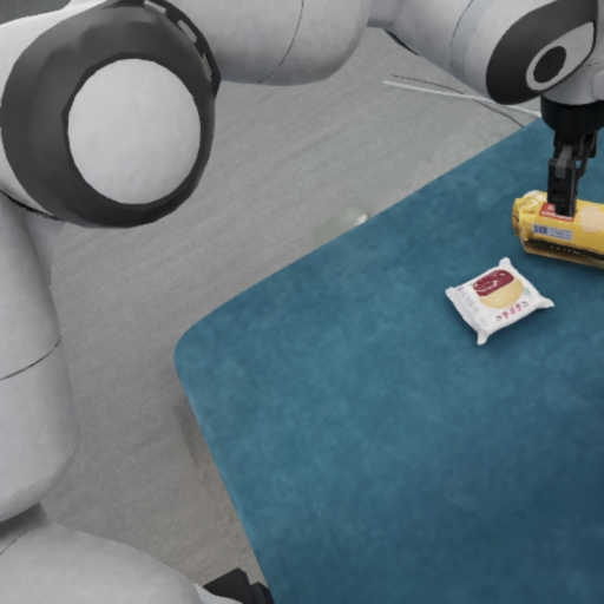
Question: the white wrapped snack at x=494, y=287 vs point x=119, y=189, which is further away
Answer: white wrapped snack at x=494, y=287

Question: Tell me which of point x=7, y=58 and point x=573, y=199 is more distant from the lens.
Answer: point x=573, y=199

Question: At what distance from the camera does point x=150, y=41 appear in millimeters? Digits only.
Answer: 336

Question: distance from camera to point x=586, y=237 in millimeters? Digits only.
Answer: 859

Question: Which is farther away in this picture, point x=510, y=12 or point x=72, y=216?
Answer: point x=510, y=12

